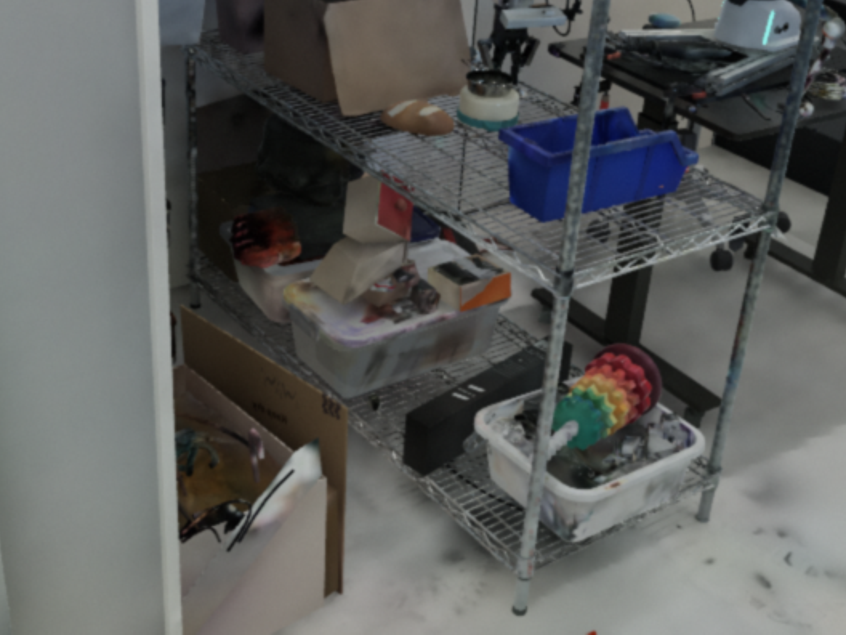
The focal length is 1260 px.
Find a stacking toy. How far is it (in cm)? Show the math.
Location: (577, 409)
Endpoints: (560, 401), (595, 442)
Apparent size = √((595 − 560)² + (442 − 401)²) = 54 px
Physical size ≈ 9.8 cm
Depth = focal length × physical size ÷ apparent size = 1260 × 9.8 ÷ 54 = 228.7 cm
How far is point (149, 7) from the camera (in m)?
1.461
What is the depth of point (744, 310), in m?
2.386
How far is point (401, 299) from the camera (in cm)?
276.4
